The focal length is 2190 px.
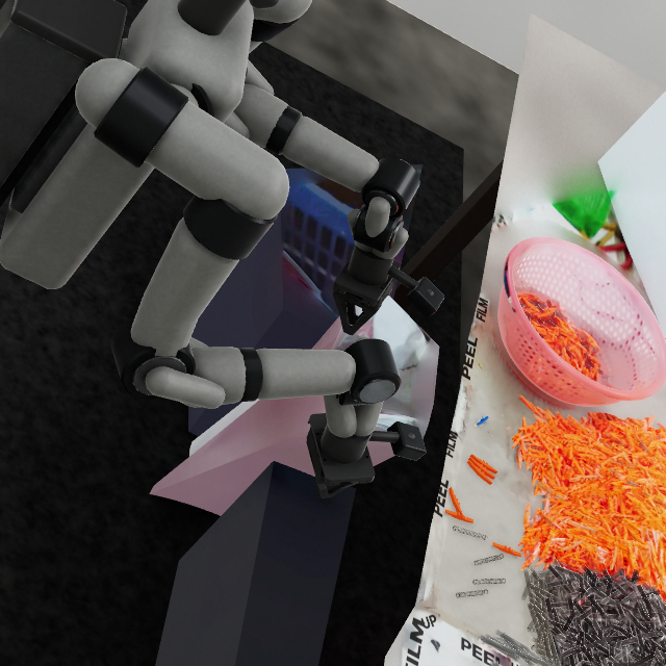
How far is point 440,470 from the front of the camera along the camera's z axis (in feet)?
14.184

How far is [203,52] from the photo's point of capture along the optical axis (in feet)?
7.977

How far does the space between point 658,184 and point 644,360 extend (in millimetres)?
405

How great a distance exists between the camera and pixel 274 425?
3.539 m

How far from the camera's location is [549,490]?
3261 millimetres

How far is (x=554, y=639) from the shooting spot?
305.3 cm

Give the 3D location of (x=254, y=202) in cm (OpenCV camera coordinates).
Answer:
(-8.5, -14.1, 236.7)

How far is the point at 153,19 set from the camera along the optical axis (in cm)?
248.1

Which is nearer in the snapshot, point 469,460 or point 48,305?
point 469,460

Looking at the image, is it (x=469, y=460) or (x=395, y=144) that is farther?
(x=395, y=144)

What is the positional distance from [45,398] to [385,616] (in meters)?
0.736

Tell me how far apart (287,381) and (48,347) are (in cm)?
140.3

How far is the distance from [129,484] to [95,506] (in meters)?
0.097

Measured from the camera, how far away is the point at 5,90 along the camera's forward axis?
8.195 ft

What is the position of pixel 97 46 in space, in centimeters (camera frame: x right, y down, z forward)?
(-26.4, -32.1, 245.7)

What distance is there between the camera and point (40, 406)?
3.828 meters

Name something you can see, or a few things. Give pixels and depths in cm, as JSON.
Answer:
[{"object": "pink plastic basket", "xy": [581, 270], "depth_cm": 355.3}]

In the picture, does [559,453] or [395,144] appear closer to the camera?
[559,453]
